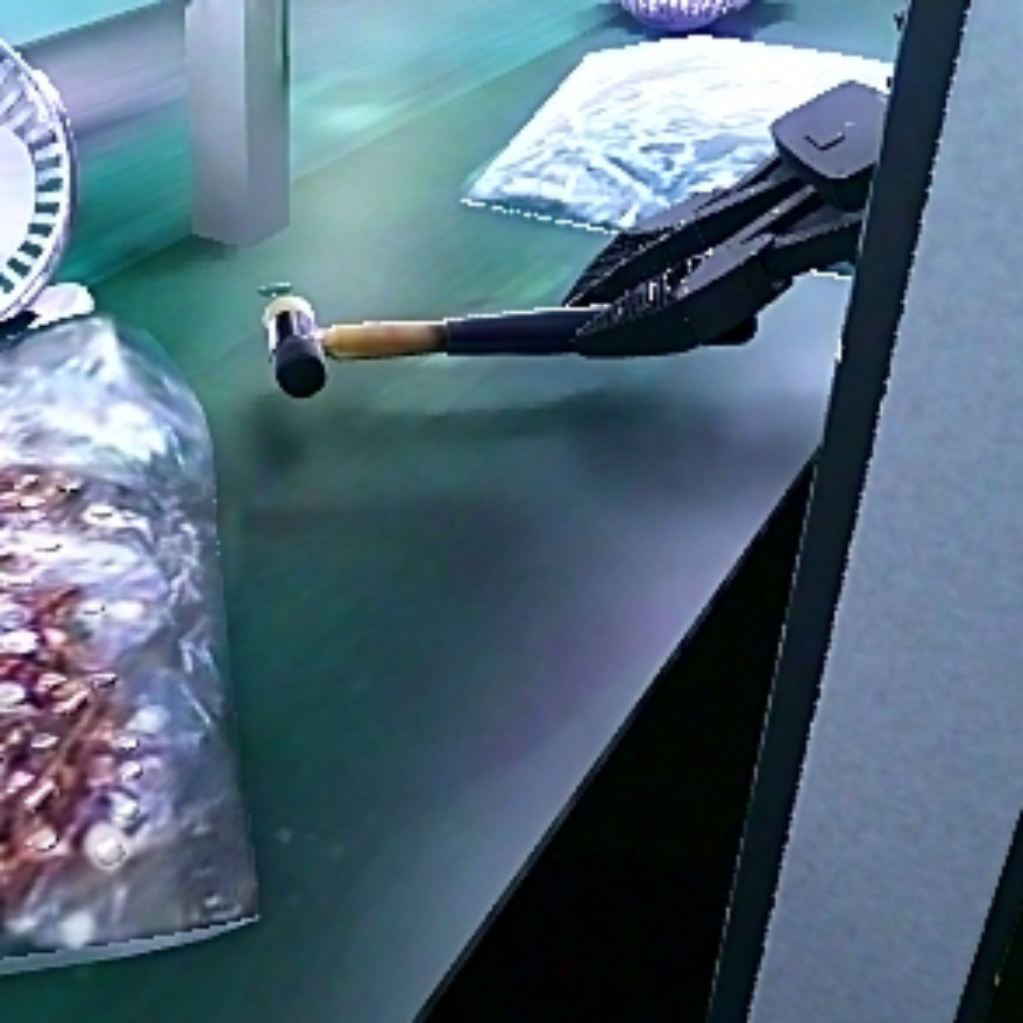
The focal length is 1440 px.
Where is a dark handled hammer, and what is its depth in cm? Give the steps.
Pixel: (494, 336)
Edge pixels: (268, 347), (572, 347)
Span in the image = 572 − 268 = 304 px
Physical span ≈ 14.1 cm
Depth = focal length × physical span ÷ span in the image = 1440 × 14.1 ÷ 304 = 66.8 cm
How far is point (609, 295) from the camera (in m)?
0.68
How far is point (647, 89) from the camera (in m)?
1.03
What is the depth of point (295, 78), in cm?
115.6
